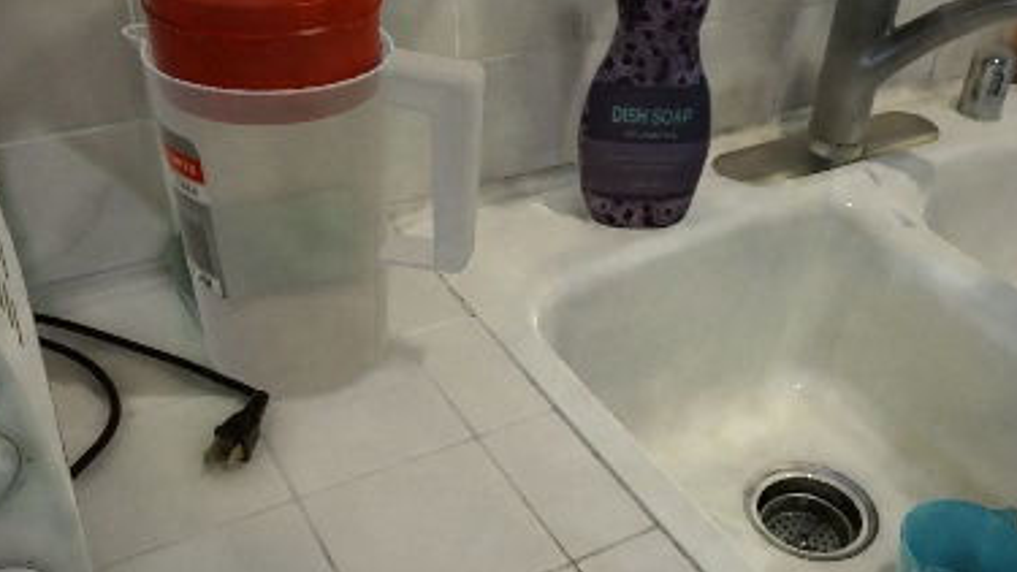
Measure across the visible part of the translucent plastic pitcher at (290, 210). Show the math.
Actual span ≈ 16.7 cm
Endpoints: (176, 209), (477, 213)
Span in the image = √((477 - 176)² + (213 - 209)²) = 301 px
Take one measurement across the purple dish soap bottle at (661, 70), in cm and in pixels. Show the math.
Actual span ≈ 7.9 cm
Endpoints: (596, 70), (704, 70)
Span in the image = 704 - 596 = 108 px
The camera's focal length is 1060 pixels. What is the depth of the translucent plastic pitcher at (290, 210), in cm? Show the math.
Depth = focal length · actual span / span in the image = 1060 · 16.7 / 301 = 58.8 cm
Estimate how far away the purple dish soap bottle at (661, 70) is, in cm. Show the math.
Depth = focal length · actual span / span in the image = 1060 · 7.9 / 108 = 77.5 cm
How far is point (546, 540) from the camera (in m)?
0.58
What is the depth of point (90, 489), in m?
0.58
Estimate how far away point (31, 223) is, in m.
0.68
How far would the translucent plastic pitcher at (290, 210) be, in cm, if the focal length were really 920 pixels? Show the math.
Depth = focal length · actual span / span in the image = 920 · 16.7 / 301 = 51.0 cm
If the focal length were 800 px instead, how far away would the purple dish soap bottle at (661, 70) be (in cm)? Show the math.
Depth = focal length · actual span / span in the image = 800 · 7.9 / 108 = 58.5 cm
